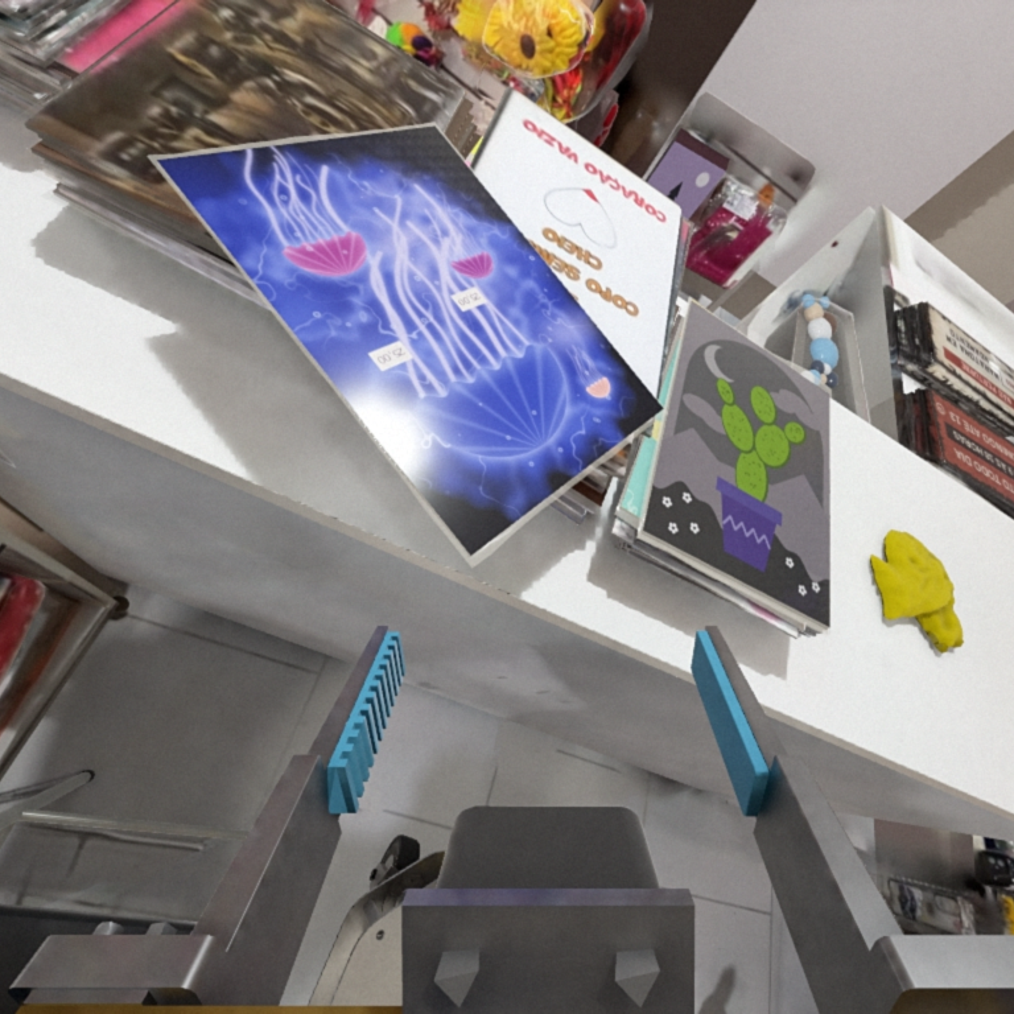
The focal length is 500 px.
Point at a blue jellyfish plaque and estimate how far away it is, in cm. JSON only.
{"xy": [412, 239], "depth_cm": 34.5}
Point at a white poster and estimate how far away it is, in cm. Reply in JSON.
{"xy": [544, 159], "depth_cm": 45.0}
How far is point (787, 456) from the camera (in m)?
0.51
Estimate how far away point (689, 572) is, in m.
0.42
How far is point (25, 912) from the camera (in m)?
0.44
